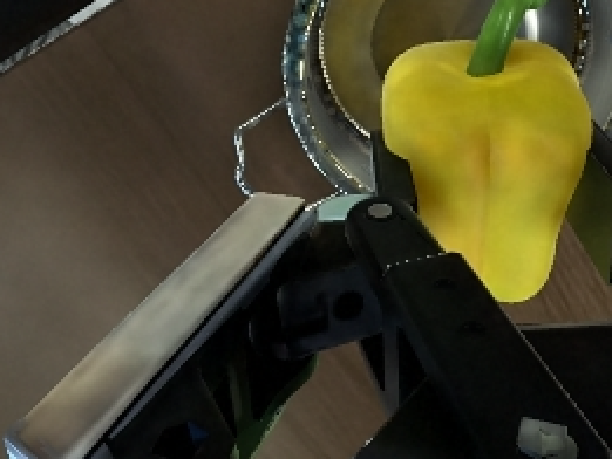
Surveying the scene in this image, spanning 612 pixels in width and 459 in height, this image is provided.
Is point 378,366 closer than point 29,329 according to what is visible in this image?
Yes

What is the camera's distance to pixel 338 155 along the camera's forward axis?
211mm

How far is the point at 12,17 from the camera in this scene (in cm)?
30.2

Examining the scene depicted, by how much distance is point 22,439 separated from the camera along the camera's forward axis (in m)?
0.082

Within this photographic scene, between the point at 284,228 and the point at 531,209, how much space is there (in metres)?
0.060

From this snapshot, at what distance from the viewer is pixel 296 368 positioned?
0.127m

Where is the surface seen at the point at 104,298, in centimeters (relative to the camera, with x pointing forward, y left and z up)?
(27.1, 7.1, -2.3)

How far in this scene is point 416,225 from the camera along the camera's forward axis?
11.9cm

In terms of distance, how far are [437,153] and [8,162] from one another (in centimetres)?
16.1

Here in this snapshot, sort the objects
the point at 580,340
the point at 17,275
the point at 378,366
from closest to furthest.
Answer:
the point at 580,340 → the point at 378,366 → the point at 17,275

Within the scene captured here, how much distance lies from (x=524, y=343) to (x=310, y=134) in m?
0.124

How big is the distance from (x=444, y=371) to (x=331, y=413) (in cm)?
21.7

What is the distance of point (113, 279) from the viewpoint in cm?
26.7

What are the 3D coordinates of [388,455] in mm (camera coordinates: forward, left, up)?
(84, -9, -24)

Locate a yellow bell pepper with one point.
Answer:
(502, 190)

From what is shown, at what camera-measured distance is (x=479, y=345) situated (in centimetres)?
8.7

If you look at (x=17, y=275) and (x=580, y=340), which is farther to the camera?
(x=17, y=275)

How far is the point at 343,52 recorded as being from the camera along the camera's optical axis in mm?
220
